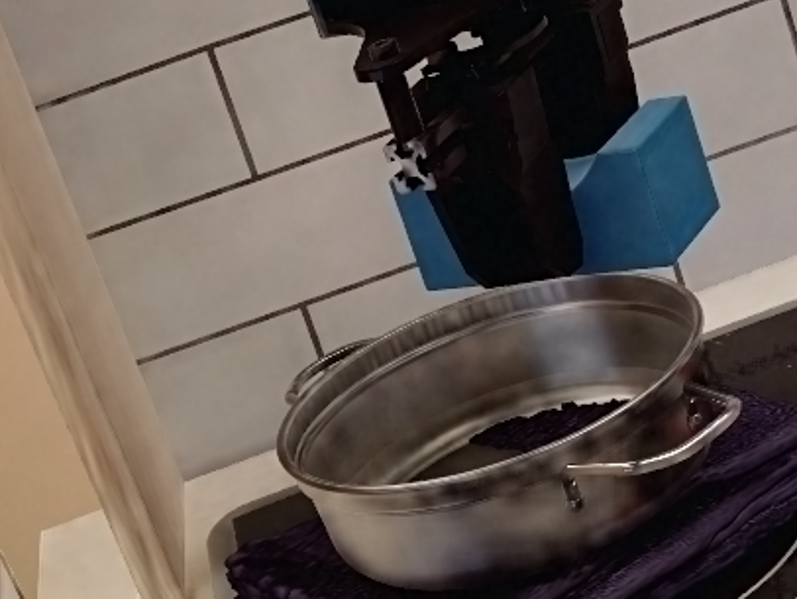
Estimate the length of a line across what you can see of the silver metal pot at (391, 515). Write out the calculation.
True span ≈ 8.7 cm
Edges: (317, 508), (702, 357)
Span in the image = √((702 − 317)² + (508 − 357)²) = 414 px
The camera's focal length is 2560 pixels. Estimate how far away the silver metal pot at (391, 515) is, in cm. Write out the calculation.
Distance from the camera = focal length × true span ÷ span in the image = 2560 × 8.7 ÷ 414 = 53.8 cm
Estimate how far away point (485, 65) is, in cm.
54.6
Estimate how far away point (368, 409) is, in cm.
59.8
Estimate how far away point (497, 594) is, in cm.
53.4
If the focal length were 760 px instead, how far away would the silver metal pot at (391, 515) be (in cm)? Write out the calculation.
Distance from the camera = focal length × true span ÷ span in the image = 760 × 8.7 ÷ 414 = 16.0 cm
